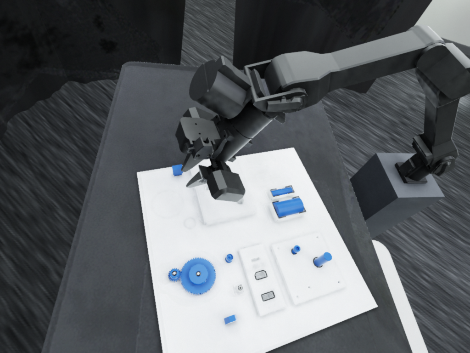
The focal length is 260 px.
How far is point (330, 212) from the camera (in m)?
0.588
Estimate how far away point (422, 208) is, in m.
0.730
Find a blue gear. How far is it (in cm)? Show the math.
Position in the image: (190, 267)
Endpoints: (180, 271), (215, 280)
Size in the image = sqrt((215 - 180)^2 + (280 - 271)^2) = 36 px
Actual size ≈ 6.2 cm
Depth = focal length * actual size / size in the image = 260 * 6.2 / 36 = 44.8 cm
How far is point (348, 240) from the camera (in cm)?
55.7
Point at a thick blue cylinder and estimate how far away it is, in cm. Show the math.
Position in the image: (286, 209)
Endpoints: (275, 210), (303, 204)
Size in the image = sqrt((303 - 275)^2 + (210 - 204)^2) = 29 px
Actual size ≈ 6.0 cm
Depth = focal length * actual size / size in the image = 260 * 6.0 / 29 = 53.8 cm
